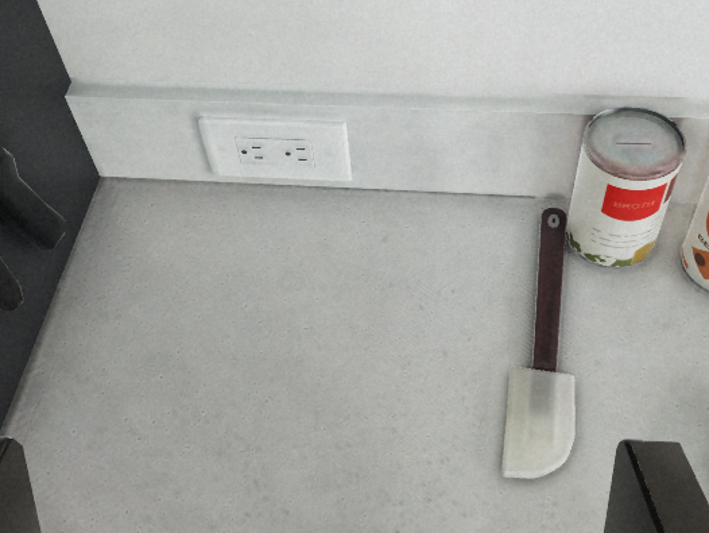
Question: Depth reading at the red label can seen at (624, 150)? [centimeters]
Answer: 66.5 centimeters

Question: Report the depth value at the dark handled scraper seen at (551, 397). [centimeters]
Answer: 65.7 centimeters

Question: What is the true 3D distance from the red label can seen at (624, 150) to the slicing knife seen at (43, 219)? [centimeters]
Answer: 45.0 centimeters

